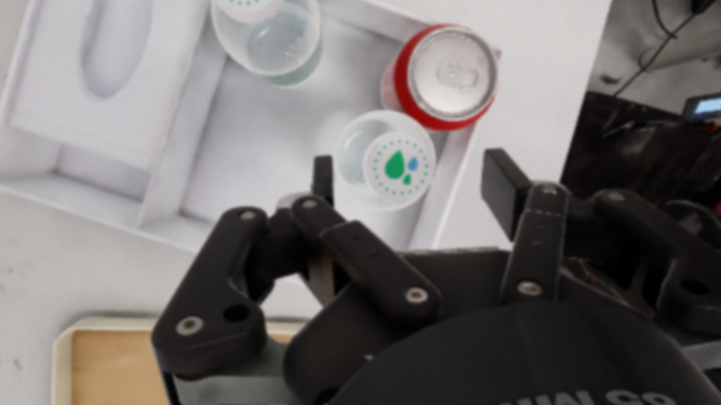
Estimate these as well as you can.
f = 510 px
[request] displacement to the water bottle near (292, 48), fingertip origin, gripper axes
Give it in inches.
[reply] 2.0 in to the left, 1.2 in up and 3.6 in forward
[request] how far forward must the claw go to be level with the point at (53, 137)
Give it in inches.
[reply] ~5.2 in
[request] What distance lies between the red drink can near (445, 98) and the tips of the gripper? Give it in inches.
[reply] ~4.3 in
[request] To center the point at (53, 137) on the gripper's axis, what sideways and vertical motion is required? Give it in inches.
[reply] 8.3 in to the left and 1.3 in down
